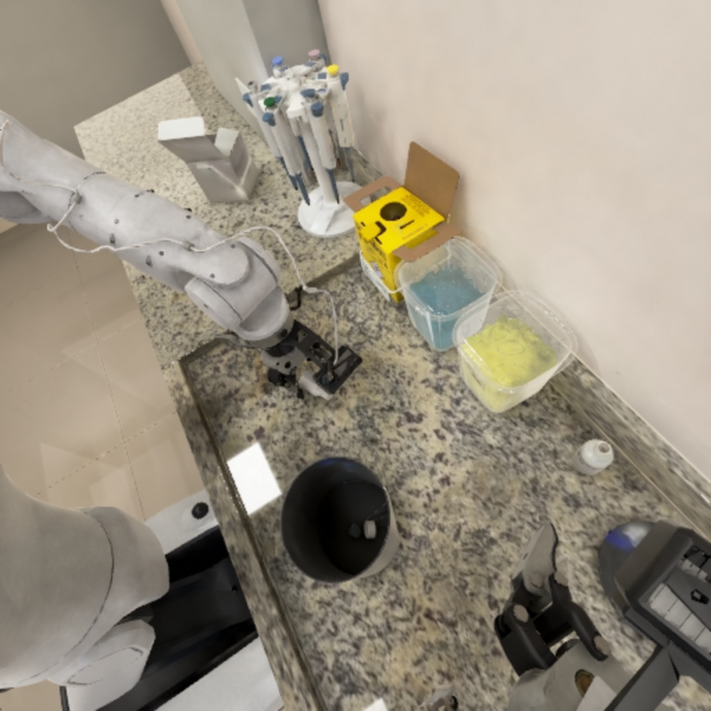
(1) does the open white carton @ x=190, y=145 exceed 41 cm in distance from the camera
Solution: Yes.
(2) The dark grey container @ x=325, y=500 vs the point at x=127, y=383: is the first one nearer the camera?
Solution: Yes.
(3) Distance of the point at x=111, y=142 from the lens? (in cm) Round it. Leave out the unit.
Solution: 124
(4) camera to the hanging pipette @ x=277, y=121 distance pls
(in cm) Round it. Leave out the unit.
Solution: 66
(5) what is distance of the point at x=256, y=275 to the camera
(in cm) Round it. Leave out the unit.
Solution: 49
